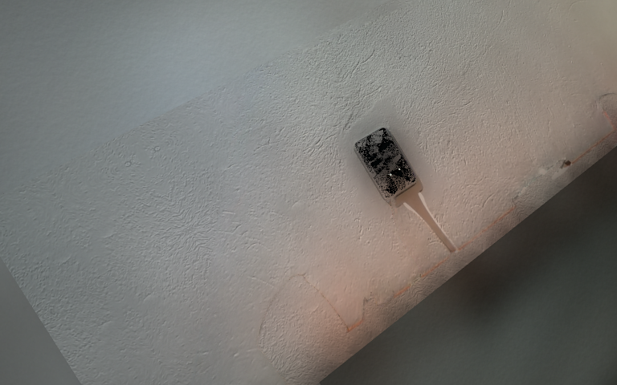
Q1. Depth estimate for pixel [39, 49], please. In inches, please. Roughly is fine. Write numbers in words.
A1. Twenty-six inches

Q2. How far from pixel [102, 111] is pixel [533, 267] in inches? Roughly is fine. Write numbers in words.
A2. Thirty inches

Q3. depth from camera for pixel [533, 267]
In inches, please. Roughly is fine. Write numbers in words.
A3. Thirty-two inches

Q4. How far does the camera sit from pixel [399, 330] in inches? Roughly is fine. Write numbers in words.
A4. Twenty-nine inches

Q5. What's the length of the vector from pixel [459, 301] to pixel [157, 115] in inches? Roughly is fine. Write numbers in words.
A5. Twenty-two inches

